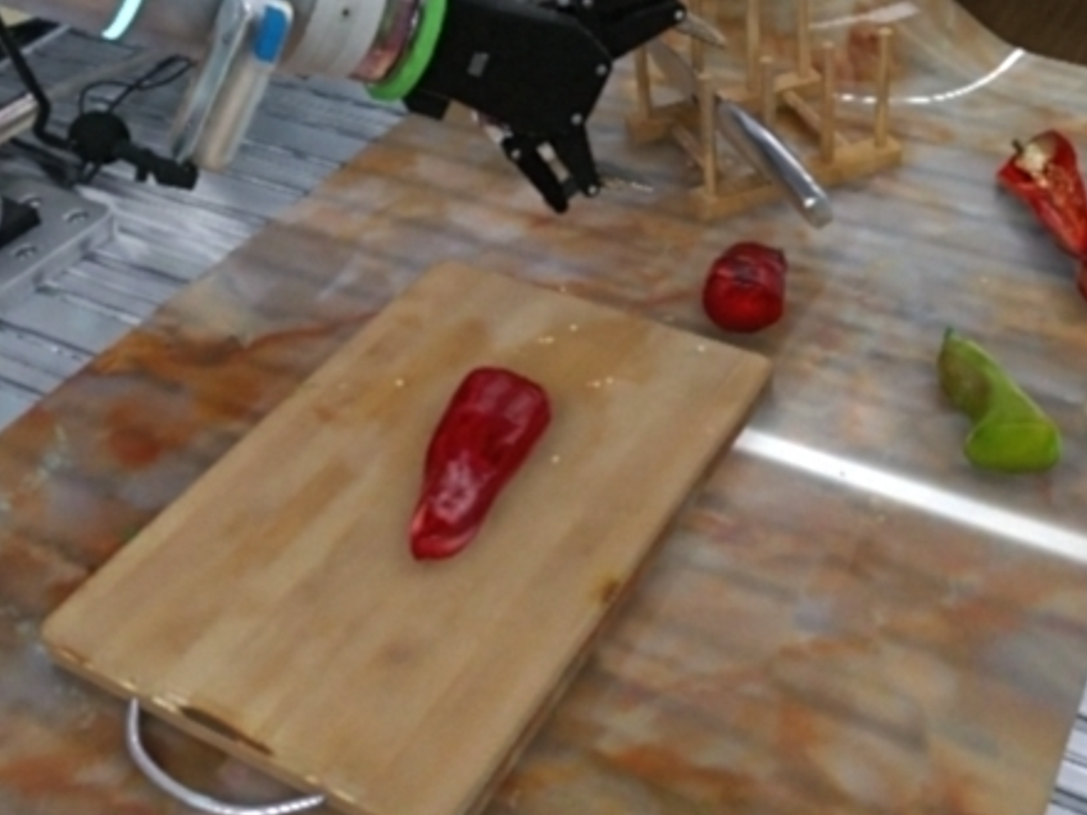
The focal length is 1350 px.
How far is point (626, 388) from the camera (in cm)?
76.3
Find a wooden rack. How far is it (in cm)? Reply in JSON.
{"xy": [843, 169], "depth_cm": 94.3}
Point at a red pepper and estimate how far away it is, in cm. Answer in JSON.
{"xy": [485, 403], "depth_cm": 72.2}
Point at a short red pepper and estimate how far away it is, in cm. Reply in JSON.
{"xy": [747, 300], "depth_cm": 80.2}
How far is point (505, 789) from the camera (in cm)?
58.4
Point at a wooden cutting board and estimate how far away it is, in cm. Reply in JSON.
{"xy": [213, 589], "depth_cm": 65.7}
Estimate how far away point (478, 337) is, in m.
0.804
